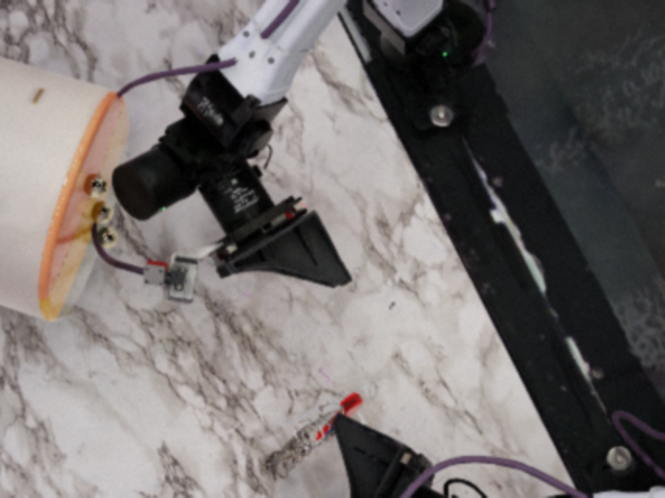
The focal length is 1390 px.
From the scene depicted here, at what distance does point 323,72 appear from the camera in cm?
158.5

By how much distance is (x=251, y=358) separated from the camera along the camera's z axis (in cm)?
147.7

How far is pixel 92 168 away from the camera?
1.307 m

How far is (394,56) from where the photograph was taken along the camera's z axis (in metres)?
1.547

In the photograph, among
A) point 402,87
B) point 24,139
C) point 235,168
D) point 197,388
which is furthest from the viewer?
point 402,87

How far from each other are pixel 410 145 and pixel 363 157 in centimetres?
5.5

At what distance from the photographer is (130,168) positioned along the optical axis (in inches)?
50.46

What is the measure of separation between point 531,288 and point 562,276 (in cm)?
3.9

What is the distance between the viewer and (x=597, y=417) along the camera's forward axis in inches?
58.59

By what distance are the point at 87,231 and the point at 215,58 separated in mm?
237

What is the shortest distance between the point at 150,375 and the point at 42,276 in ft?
0.765

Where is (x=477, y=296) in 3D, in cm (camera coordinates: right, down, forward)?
(15.9, 5.2, 151.9)

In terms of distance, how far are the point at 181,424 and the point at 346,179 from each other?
0.328 meters

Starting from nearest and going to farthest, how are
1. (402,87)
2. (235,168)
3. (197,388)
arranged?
(235,168) < (197,388) < (402,87)

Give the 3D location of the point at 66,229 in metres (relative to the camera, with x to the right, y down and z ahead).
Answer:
(-0.246, -0.018, 1.278)

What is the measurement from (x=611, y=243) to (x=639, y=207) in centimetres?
5.6

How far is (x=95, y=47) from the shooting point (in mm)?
1570

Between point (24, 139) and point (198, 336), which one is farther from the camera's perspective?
point (198, 336)

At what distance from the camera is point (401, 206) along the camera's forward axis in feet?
5.064

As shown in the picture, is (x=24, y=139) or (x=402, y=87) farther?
(x=402, y=87)

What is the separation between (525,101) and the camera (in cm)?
159.3

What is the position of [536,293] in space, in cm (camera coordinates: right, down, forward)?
(22.4, 4.9, 152.5)

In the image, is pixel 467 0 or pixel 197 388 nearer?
pixel 197 388
